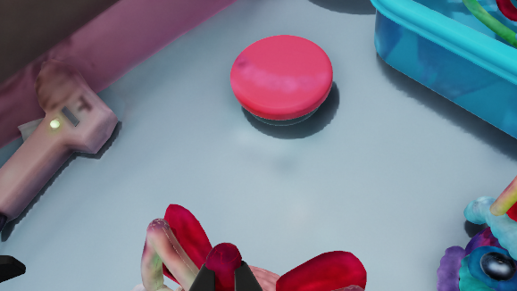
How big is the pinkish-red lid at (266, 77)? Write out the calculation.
Real span ≈ 7.0 cm
Endpoints: (230, 77), (333, 77)
Span in pixels = 333 − 230 = 103 px
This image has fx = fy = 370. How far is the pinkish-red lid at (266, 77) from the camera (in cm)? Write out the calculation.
Distance = focal length × real span / span in pixels = 370 × 7.0 / 103 = 25.1 cm
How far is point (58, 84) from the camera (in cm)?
30.5
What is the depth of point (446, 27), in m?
0.203
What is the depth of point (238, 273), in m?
0.091
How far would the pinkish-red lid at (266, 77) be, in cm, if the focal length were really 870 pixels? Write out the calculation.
Distance = focal length × real span / span in pixels = 870 × 7.0 / 103 = 59.1 cm
